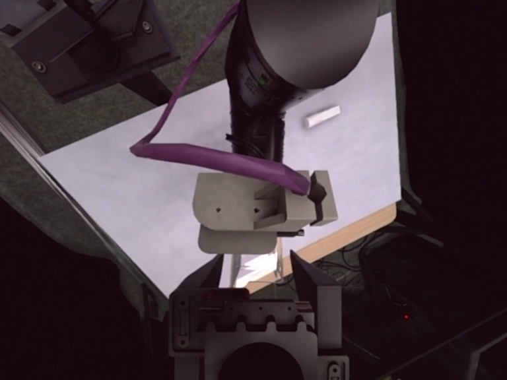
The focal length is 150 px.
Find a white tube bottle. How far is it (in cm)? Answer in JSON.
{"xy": [309, 121], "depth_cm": 34.2}
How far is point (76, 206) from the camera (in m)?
0.833
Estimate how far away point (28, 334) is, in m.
0.570
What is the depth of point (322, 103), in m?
0.360
